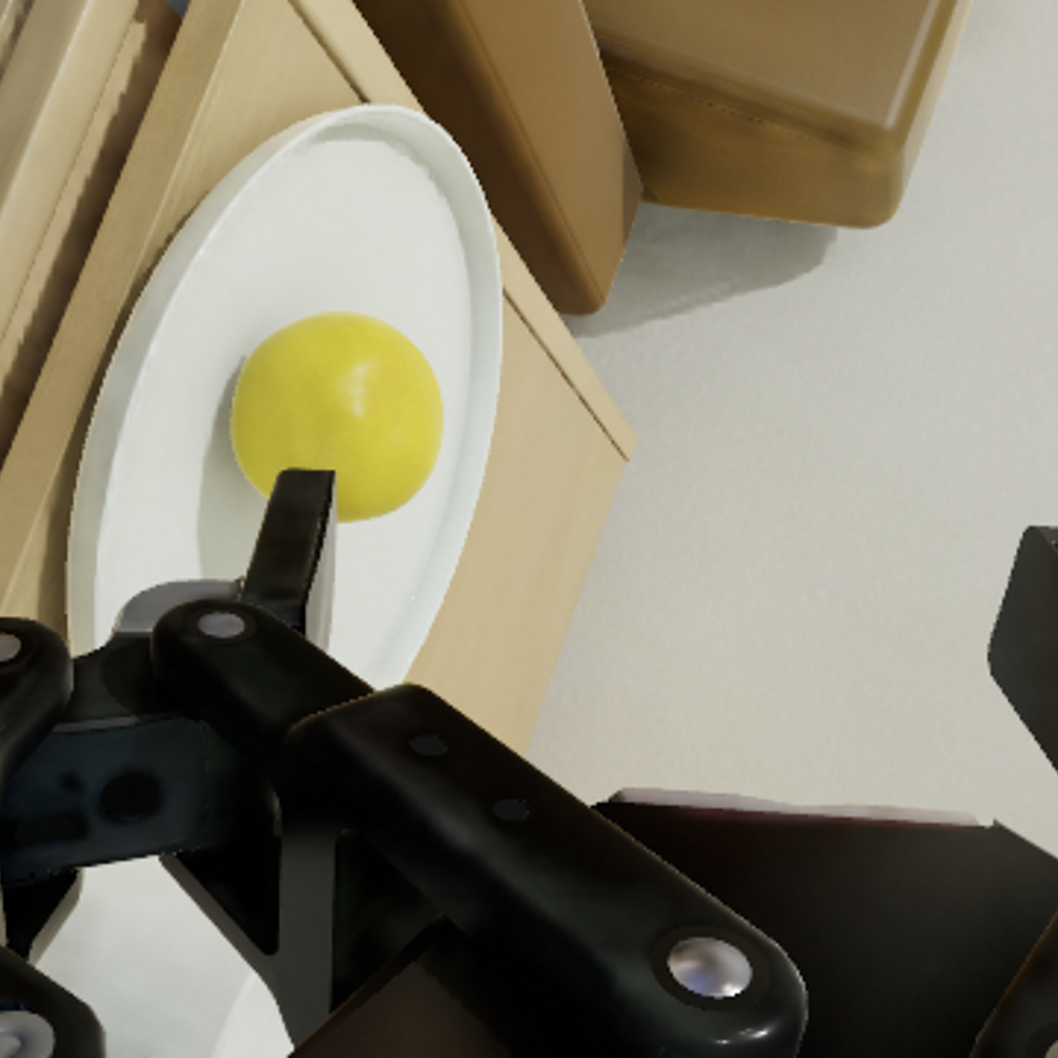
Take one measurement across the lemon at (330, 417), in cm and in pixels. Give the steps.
Actual size ≈ 6.7 cm
Endpoints: (232, 417), (443, 417)
Size in the image = 443 - 232 = 211 px
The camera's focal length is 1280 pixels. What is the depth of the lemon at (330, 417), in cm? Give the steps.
Distance = focal length × actual size / size in the image = 1280 × 6.7 / 211 = 40.6 cm
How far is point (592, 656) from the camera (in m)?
0.90
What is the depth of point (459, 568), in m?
0.65
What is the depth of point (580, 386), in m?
0.73
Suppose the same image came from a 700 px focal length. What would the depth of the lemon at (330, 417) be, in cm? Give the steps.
Distance = focal length × actual size / size in the image = 700 × 6.7 / 211 = 22.2 cm
